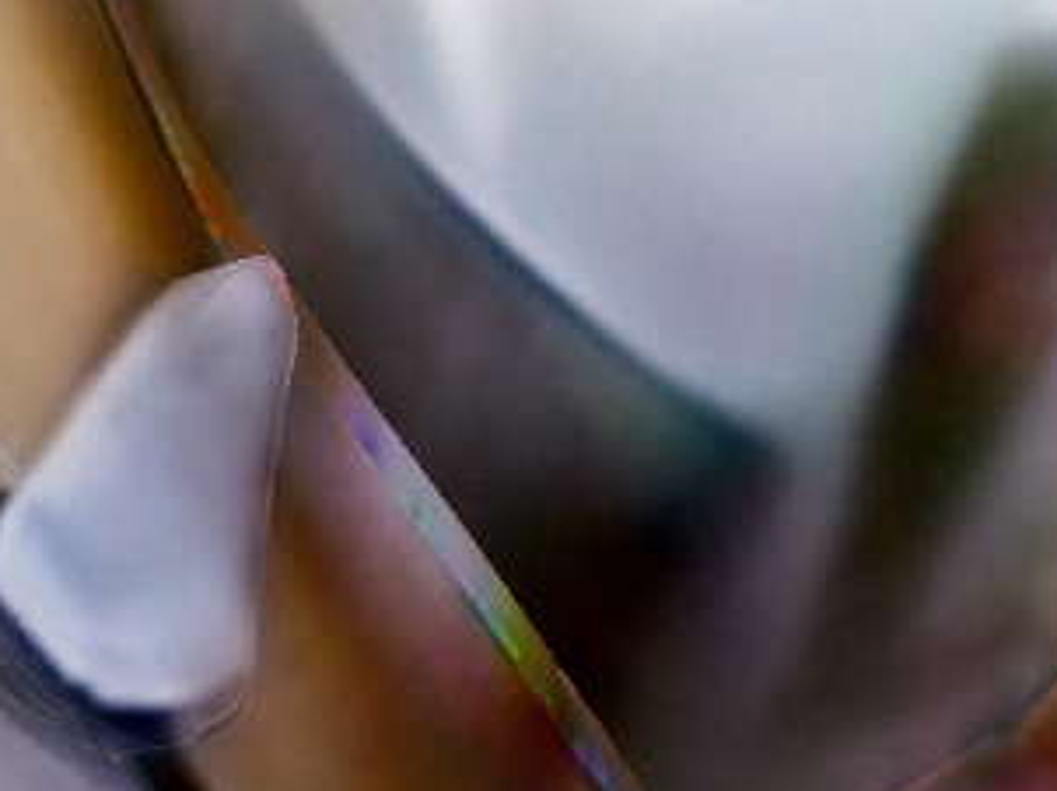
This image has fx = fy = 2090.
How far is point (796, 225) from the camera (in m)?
0.737
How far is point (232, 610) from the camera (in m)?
0.726
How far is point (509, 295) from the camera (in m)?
0.753
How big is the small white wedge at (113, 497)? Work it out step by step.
Real size ≈ 14.7 cm
Opposite edges: (79, 737), (140, 318)
Apparent size = √((140 - 79)² + (737 - 318)²) = 423 px
